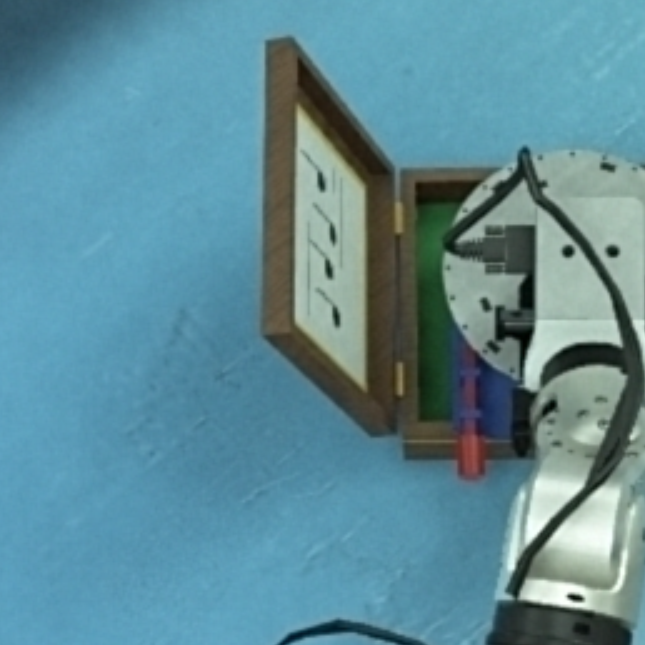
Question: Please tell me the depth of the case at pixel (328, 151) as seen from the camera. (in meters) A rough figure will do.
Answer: 1.2 metres

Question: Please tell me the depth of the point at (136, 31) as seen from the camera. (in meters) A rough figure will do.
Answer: 1.4 metres

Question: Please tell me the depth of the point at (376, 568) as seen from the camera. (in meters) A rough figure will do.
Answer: 1.2 metres

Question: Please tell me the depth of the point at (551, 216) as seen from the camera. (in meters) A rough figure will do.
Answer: 1.1 metres

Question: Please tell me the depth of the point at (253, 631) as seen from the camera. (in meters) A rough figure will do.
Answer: 1.2 metres

